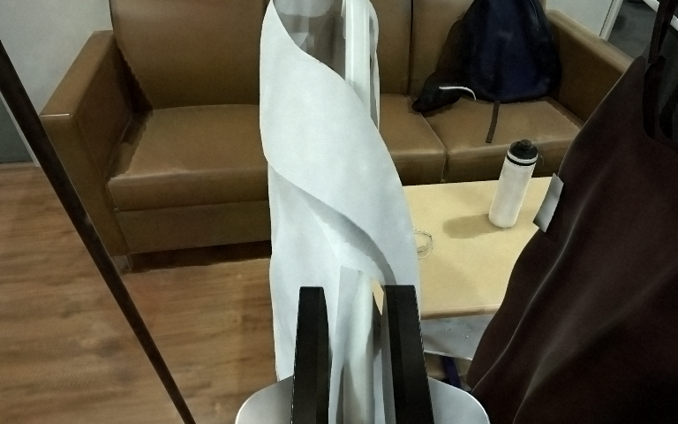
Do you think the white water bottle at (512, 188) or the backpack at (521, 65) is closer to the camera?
the white water bottle
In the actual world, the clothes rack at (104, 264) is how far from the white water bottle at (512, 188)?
1.01 metres
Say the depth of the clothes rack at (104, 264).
0.60 metres
